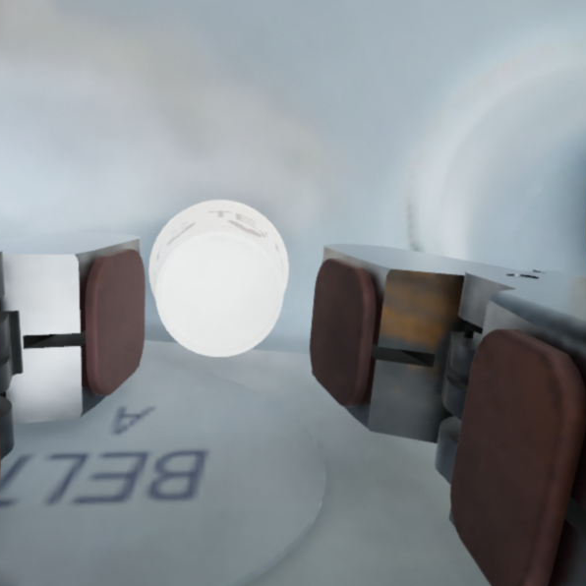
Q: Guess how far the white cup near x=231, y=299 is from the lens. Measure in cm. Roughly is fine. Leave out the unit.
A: 16
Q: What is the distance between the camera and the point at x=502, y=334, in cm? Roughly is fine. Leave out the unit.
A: 7
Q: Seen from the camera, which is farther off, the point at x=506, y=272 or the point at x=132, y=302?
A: point at x=132, y=302
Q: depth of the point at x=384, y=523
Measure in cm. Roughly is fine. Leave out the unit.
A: 11
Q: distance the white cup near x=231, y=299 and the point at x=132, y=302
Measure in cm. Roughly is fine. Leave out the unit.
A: 4
